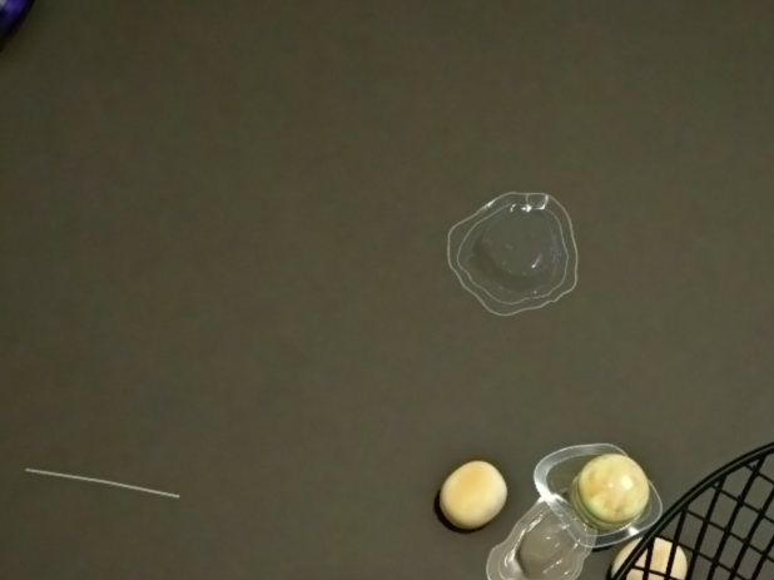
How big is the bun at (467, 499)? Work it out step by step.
Physical size ≈ 2.4 cm
Edges: (448, 519), (497, 471)
Size in the image = √((497 - 448)² + (519 - 471)²) = 69 px
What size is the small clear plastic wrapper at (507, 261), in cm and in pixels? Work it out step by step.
Physical size ≈ 4.8 cm
Edges: (466, 289), (571, 219)
Size in the image = √((571 - 466)² + (289 - 219)²) = 126 px
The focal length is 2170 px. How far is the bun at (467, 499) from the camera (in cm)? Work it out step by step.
Distance = focal length · physical size / size in the image = 2170 · 2.4 / 69 = 75.5 cm
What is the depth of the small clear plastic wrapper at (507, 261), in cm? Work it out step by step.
Distance = focal length · physical size / size in the image = 2170 · 4.8 / 126 = 82.7 cm
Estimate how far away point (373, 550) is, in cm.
73.8
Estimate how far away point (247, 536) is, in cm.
74.2
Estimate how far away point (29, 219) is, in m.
0.812
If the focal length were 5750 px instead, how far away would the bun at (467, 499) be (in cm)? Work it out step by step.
Distance = focal length · physical size / size in the image = 5750 · 2.4 / 69 = 200.0 cm
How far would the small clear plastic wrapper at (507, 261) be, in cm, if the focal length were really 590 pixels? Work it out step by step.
Distance = focal length · physical size / size in the image = 590 · 4.8 / 126 = 22.5 cm
